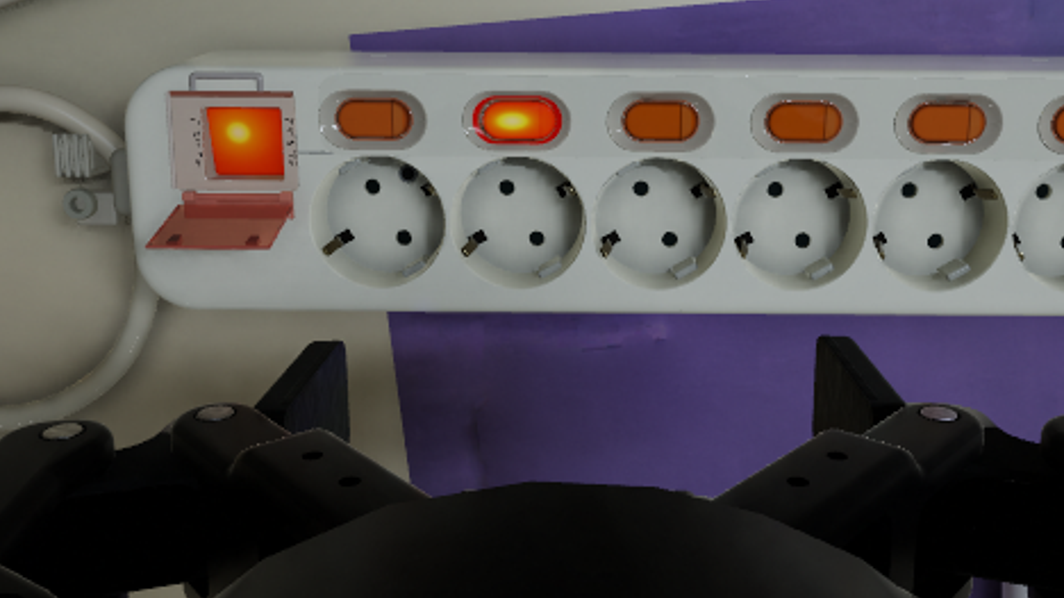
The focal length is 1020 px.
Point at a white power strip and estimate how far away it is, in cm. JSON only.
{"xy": [655, 133], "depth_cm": 29.6}
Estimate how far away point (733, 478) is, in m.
0.361
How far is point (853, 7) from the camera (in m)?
0.330
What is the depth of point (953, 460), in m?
0.131
